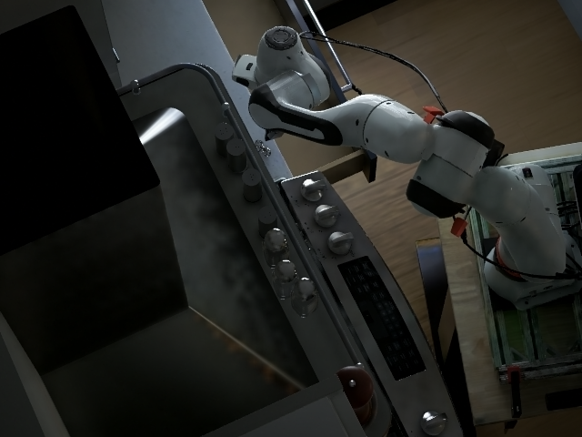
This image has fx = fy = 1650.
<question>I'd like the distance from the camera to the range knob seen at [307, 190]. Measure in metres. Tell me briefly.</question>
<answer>That's 3.67 m.</answer>
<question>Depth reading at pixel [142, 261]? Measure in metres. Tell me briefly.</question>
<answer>About 2.19 m.</answer>
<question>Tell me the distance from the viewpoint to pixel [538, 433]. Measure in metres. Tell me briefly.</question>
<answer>4.43 m.</answer>
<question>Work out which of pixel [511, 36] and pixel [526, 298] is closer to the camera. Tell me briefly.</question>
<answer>It looks like pixel [526, 298] is nearer.</answer>
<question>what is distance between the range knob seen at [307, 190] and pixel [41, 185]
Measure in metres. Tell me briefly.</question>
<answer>Close to 1.23 m.</answer>
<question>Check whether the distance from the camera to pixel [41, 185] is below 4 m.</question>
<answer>yes</answer>
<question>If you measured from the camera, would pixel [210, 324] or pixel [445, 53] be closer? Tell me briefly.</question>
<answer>Pixel [210, 324], by the look of it.</answer>
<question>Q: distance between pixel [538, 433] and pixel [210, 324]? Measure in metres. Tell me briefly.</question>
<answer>Looks like 2.13 m.</answer>
